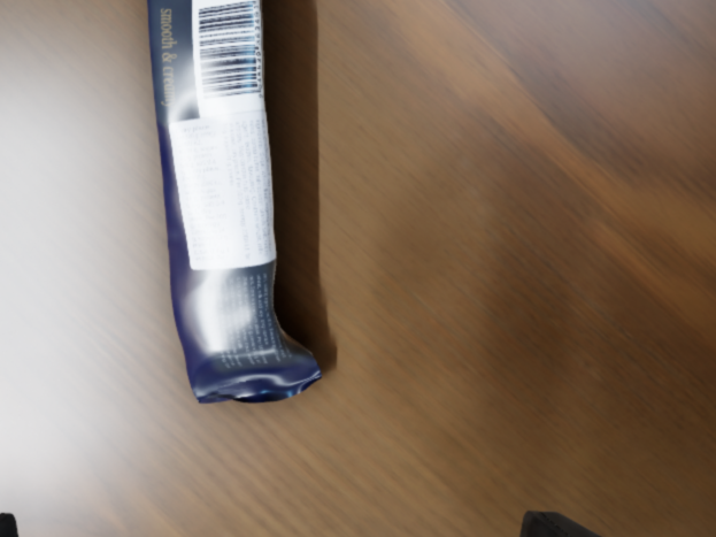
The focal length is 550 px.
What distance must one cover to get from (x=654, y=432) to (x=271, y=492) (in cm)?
12.0

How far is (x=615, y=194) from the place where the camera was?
0.571ft

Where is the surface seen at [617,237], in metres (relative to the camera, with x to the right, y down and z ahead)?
(0.073, -0.009, 0.176)

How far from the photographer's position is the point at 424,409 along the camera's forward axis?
0.595ft

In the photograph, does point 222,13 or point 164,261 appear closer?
point 222,13

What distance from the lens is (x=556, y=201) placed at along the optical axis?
17.3cm

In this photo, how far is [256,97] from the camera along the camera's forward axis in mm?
143

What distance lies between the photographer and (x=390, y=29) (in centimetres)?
16.4

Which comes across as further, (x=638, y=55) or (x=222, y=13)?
(x=638, y=55)

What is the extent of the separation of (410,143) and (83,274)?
0.369 feet

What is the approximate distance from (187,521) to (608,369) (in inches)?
5.69

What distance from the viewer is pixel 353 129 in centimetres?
16.7

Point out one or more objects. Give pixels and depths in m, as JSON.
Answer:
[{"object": "dark blue candy bar", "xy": [232, 245], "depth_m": 0.148}]

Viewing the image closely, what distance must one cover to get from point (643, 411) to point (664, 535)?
41 mm

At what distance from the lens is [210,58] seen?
0.460 ft

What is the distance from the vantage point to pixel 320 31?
16.3 cm

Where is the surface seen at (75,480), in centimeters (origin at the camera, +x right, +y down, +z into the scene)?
(-9.9, 7.4, 18.0)
